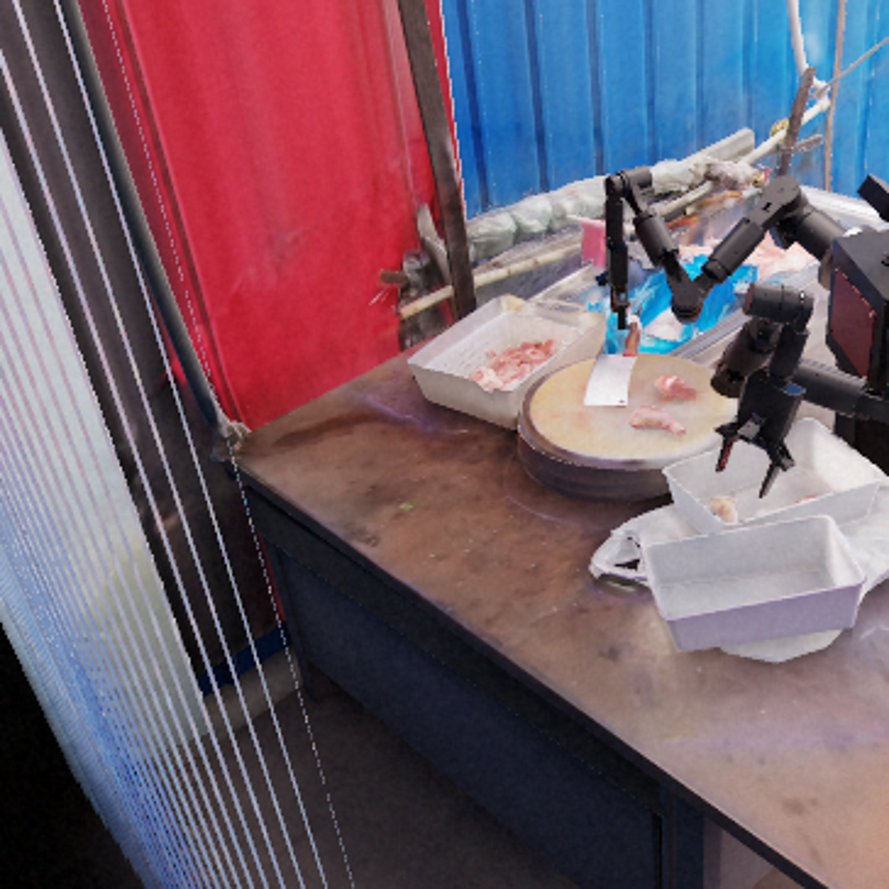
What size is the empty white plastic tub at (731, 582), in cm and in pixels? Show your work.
True size: about 34.1 cm
Opposite edges: (654, 601), (862, 566)
Apparent size = sqrt((862 - 654)^2 + (601 - 566)^2) = 211 px
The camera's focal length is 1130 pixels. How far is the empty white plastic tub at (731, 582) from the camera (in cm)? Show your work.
Depth = focal length * true size / apparent size = 1130 * 34.1 / 211 = 182.6 cm
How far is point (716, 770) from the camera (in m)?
1.68
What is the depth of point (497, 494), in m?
2.32
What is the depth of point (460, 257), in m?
2.86
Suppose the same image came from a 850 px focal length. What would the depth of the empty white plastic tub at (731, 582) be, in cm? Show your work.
Depth = focal length * true size / apparent size = 850 * 34.1 / 211 = 137.4 cm
